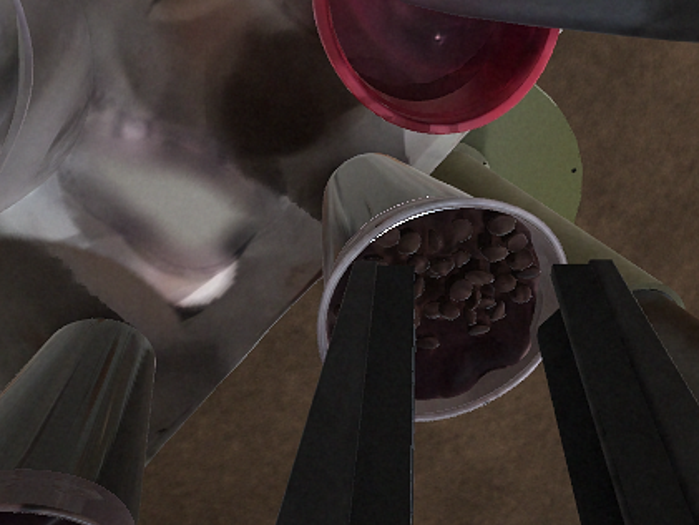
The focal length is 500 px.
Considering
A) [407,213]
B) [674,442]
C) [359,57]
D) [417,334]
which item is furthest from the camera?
[359,57]

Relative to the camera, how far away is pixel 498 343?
188 millimetres

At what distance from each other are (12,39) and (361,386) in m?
0.17

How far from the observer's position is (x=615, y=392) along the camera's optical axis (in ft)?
0.23

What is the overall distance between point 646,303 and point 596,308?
1.492ft

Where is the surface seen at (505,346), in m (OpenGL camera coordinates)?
(0.062, -0.033, -0.188)

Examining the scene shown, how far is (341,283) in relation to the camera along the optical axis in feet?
0.55

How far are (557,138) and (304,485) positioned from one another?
1.12 meters

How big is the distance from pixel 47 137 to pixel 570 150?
3.461 feet

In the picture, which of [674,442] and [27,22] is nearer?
[674,442]

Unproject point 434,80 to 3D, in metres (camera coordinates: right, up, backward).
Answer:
(0.041, 0.086, -0.231)

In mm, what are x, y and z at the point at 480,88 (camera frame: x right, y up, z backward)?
(61, 80, -222)

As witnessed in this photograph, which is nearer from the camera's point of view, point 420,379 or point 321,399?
point 321,399

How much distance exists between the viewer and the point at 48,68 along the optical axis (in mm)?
206

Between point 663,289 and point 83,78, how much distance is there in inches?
20.62

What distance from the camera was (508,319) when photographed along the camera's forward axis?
0.19 metres

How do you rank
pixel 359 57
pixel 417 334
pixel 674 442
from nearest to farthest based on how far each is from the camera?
pixel 674 442 < pixel 417 334 < pixel 359 57

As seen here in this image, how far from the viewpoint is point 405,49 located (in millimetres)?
223

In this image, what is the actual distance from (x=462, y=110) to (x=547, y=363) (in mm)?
147

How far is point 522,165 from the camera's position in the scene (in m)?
1.05

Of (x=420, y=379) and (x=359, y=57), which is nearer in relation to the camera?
(x=420, y=379)

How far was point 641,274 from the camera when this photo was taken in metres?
0.49

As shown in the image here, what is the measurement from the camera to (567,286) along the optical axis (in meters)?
0.09
